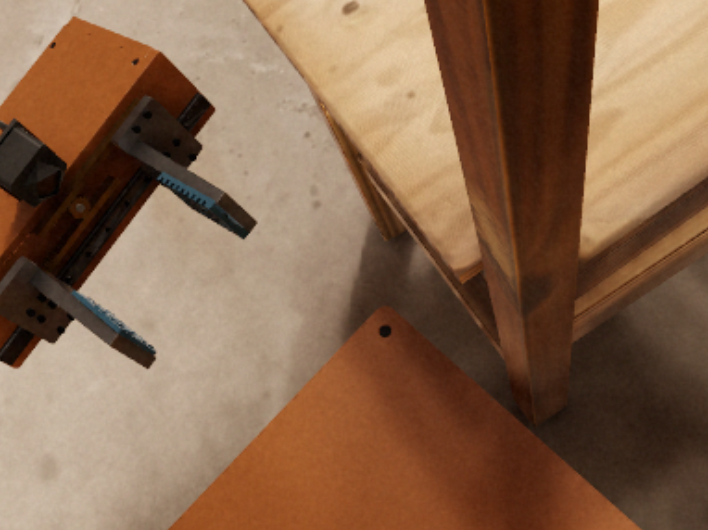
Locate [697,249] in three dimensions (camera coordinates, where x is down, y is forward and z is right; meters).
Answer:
(-0.014, 0.805, 0.309)

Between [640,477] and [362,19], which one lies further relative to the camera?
[640,477]

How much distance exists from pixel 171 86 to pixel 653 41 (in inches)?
14.56

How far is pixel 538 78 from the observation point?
33.3cm

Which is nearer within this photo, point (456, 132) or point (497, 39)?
point (497, 39)

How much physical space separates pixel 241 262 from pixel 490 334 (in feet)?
1.443

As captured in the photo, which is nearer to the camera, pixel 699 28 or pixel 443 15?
pixel 443 15

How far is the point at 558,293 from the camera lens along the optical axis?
598mm

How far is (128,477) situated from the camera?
1.106 m

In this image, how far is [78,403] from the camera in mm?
1153

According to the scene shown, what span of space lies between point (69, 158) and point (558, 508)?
52.8 centimetres

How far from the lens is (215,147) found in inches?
48.75

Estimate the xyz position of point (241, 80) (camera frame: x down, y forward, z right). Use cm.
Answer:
(-25.7, 126.5, -15.7)

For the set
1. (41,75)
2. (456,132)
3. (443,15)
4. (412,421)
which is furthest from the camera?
(412,421)

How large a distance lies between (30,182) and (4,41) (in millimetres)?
1113

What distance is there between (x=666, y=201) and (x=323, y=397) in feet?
1.220

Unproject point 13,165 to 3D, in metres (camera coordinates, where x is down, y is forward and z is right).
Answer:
(-0.041, 0.370, -0.140)

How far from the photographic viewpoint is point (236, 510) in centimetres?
81.0

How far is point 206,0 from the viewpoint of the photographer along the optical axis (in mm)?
1321

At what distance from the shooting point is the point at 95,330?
35.1 cm

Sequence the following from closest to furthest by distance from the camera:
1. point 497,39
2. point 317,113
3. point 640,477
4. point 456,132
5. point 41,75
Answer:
1. point 497,39
2. point 456,132
3. point 41,75
4. point 640,477
5. point 317,113

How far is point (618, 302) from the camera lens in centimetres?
80.5

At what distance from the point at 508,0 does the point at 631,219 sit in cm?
34.5
